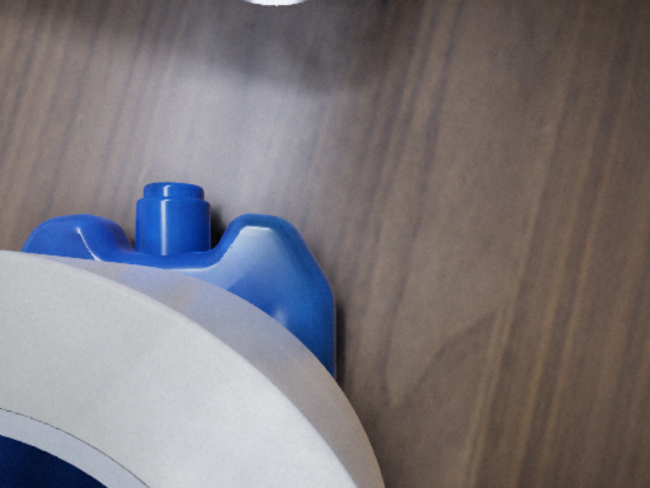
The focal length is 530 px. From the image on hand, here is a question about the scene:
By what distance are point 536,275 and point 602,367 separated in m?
0.033

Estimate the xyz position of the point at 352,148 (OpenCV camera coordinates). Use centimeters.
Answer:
(0.8, -2.9, 15.9)

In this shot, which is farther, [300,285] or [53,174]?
[53,174]

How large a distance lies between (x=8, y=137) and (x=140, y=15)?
0.054 metres

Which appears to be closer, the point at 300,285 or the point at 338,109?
the point at 300,285

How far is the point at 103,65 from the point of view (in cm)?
16.1

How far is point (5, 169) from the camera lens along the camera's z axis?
0.521 ft

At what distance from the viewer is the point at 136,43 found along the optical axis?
16.1 cm

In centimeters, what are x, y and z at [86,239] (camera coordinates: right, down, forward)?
(-5.9, -0.1, 13.2)

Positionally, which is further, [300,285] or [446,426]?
[446,426]

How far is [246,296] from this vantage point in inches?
5.12

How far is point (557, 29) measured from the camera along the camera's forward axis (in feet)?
0.528

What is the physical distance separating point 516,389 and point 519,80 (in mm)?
92

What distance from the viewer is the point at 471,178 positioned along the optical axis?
0.158 m

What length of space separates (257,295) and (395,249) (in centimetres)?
4.7

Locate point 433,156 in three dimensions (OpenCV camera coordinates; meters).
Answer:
(0.033, -0.026, 0.158)

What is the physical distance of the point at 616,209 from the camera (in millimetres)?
157

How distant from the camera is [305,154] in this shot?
0.521ft

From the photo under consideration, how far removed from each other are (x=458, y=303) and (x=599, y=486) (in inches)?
2.58

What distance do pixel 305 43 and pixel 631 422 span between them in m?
0.147

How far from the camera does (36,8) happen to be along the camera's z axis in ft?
0.532
